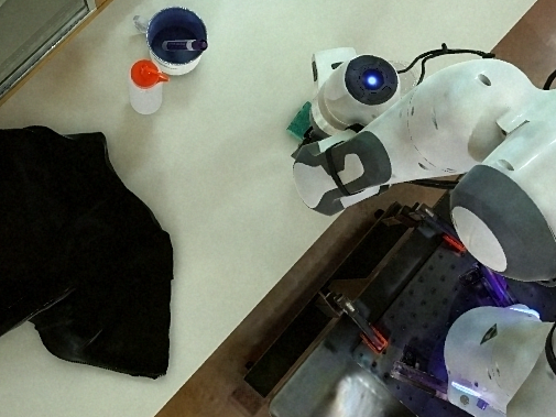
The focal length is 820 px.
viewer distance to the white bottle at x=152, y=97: 124 centimetres
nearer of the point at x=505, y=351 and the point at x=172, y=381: the point at x=505, y=351
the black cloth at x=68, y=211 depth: 125 centimetres
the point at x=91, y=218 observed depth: 126 centimetres
